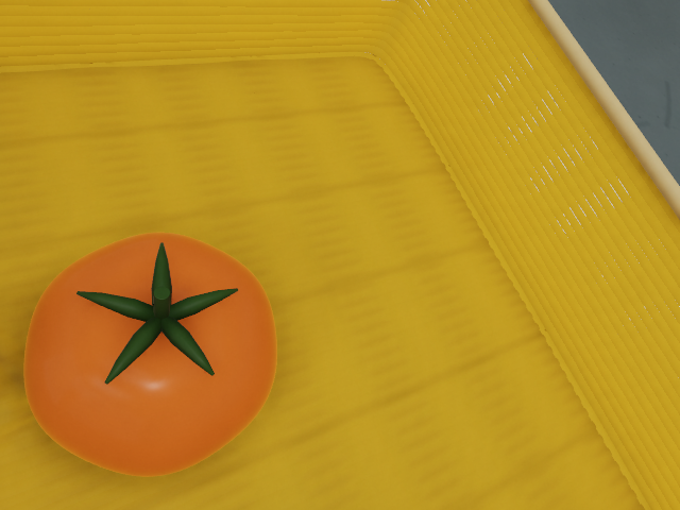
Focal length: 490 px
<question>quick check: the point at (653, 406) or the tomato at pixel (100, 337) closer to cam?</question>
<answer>tomato at pixel (100, 337)</answer>
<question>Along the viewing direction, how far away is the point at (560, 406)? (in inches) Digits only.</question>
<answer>7.9</answer>
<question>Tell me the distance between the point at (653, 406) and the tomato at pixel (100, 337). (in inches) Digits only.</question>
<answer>7.8</answer>
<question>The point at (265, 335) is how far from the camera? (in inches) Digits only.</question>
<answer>5.1</answer>
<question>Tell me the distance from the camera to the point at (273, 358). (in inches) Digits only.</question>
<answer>5.2</answer>
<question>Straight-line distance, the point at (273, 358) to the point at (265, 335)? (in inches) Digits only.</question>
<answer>0.3</answer>
